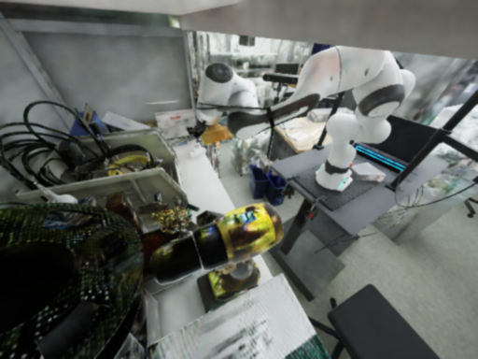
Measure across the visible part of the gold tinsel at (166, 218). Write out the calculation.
Physical size ≈ 11.6 cm
Opposite edges: (135, 213), (194, 223)
Size in pixels = sqrt((194 - 135)^2 + (223 - 213)^2) = 60 px
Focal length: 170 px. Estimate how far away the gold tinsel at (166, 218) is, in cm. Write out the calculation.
Depth = focal length * physical size / size in pixels = 170 * 11.6 / 60 = 32.9 cm
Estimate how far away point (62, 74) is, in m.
0.514
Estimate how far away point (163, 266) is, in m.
0.174
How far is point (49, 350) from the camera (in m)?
0.136
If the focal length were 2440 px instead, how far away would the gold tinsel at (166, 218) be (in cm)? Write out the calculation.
Depth = focal length * physical size / size in pixels = 2440 * 11.6 / 60 = 471.7 cm
